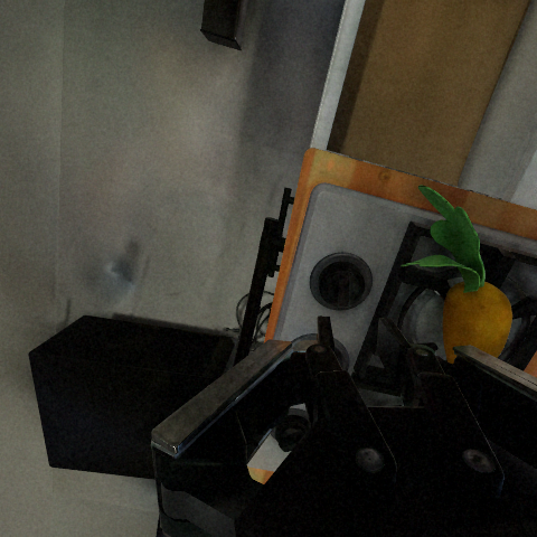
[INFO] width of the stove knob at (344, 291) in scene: 4 cm
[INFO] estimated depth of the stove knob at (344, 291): 21 cm
